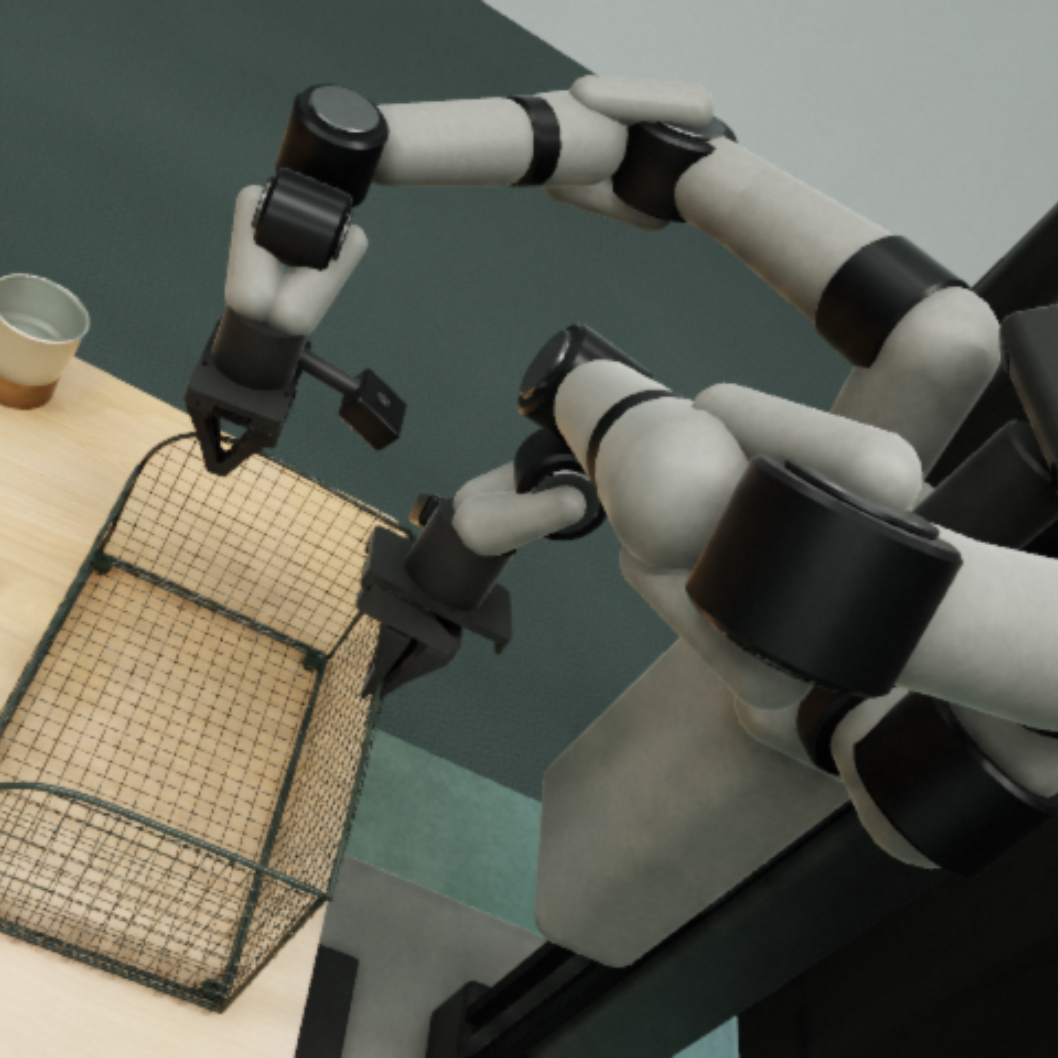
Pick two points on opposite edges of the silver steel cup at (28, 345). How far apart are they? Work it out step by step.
Physical span: about 10.8 cm
Endpoints: (12, 407), (46, 280)
Span in the image = sqrt((46 - 12)^2 + (407 - 280)^2) = 131 px
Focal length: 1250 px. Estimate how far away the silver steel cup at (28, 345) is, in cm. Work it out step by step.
Depth = focal length * physical span / span in the image = 1250 * 10.8 / 131 = 103.1 cm
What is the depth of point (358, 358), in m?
2.394
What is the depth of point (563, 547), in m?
2.338
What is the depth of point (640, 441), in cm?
51.4
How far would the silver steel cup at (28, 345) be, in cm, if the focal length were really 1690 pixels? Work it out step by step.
Depth = focal length * physical span / span in the image = 1690 * 10.8 / 131 = 139.3 cm
